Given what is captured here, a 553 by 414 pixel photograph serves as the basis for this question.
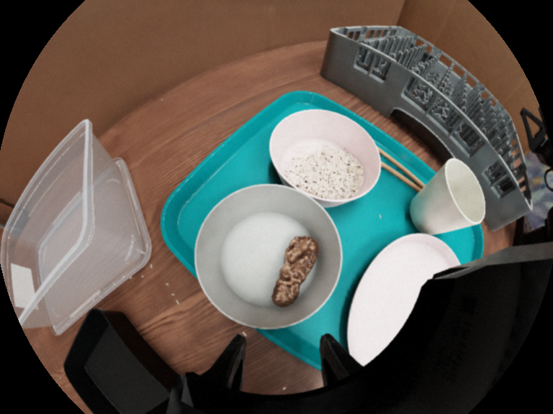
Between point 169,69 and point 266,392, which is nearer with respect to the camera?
point 266,392

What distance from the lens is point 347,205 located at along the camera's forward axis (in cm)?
21.5

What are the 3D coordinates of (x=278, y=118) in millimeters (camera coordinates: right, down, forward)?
(3, -130, 263)

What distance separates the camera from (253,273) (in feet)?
0.602

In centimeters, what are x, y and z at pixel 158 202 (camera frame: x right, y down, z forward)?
(-15.2, -0.6, 21.9)

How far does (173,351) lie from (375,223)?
27.8 cm

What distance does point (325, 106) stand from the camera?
10.57 inches

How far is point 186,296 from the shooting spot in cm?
18.0

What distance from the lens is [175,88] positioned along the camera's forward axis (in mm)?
311

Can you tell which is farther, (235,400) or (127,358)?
(127,358)

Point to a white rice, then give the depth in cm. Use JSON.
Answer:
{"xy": [338, 169], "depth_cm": 21.6}

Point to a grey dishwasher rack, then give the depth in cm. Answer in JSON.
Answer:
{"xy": [489, 156], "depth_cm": 15.7}

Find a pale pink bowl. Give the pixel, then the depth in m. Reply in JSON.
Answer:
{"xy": [304, 134], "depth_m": 0.233}

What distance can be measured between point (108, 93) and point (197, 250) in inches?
14.17

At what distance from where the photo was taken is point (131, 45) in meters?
0.182

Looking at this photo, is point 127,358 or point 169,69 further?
point 169,69

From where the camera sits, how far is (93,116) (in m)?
0.227

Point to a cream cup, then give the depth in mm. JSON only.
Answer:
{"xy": [447, 203], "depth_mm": 137}

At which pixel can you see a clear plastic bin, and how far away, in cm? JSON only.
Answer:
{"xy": [83, 247], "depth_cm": 9.3}

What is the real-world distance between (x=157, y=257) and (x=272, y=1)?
1.705ft

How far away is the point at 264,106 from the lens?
281 millimetres

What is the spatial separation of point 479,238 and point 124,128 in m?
0.663
